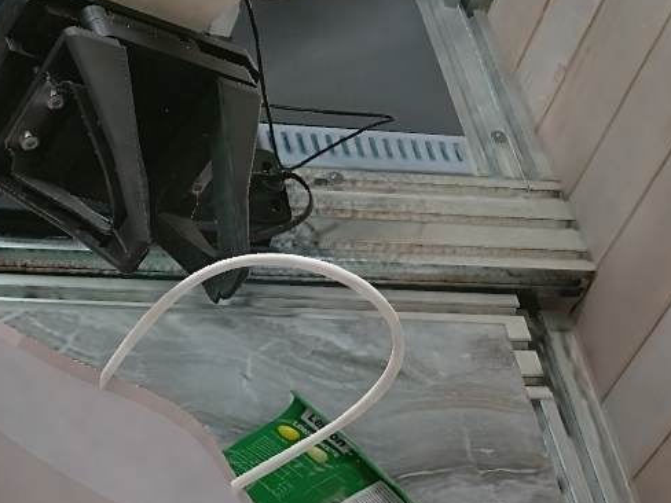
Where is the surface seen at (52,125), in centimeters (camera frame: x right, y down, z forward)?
(-9.7, -4.3, 47.3)

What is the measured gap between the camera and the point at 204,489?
18.80 inches

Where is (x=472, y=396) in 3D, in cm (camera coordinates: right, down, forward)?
(8.4, 9.0, 86.9)

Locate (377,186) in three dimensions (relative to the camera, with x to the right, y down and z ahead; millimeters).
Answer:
(29, -46, 992)

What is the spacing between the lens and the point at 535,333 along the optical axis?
1005 mm

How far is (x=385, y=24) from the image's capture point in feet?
3.661

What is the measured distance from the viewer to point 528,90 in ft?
3.593

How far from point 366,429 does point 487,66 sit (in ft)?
1.324

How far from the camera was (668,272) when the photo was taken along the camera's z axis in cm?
89.4

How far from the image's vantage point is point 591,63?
100.1cm

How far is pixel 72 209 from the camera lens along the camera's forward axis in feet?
1.485

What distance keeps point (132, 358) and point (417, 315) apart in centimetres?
20.8

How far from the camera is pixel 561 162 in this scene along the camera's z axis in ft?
3.401

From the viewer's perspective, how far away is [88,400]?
0.474 metres
